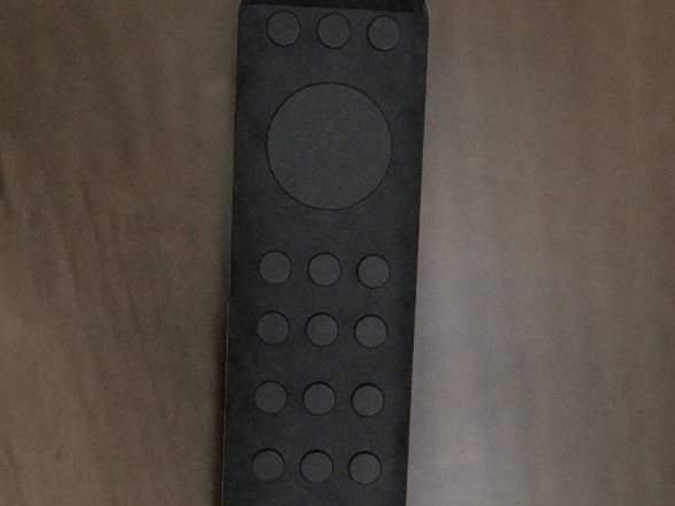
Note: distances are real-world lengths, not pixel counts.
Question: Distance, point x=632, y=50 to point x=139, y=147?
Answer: 11.9 cm

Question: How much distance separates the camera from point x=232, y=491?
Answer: 17.0 cm

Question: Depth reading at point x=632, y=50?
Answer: 18.7 cm

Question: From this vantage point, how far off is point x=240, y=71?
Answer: 16.5 cm

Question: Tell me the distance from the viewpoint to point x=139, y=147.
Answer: 18.5 cm

